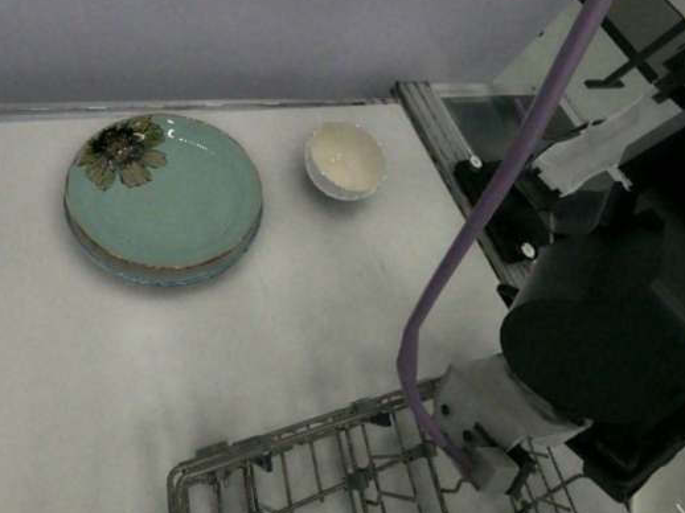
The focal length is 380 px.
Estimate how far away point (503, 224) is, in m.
0.655
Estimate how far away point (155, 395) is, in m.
0.364
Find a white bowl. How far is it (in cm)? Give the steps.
Location: (331, 146)
Edge pixels: (309, 137), (380, 185)
Size in the image = sqrt((380 - 309)**2 + (185 - 137)**2) = 86 px
Actual size ~ 12.1 cm
Depth = focal length * actual size / size in the image = 380 * 12.1 / 86 = 53.5 cm
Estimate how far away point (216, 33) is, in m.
0.512
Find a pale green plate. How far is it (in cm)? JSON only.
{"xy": [119, 205], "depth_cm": 41.1}
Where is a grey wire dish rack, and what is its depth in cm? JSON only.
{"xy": [224, 463], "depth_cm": 22.6}
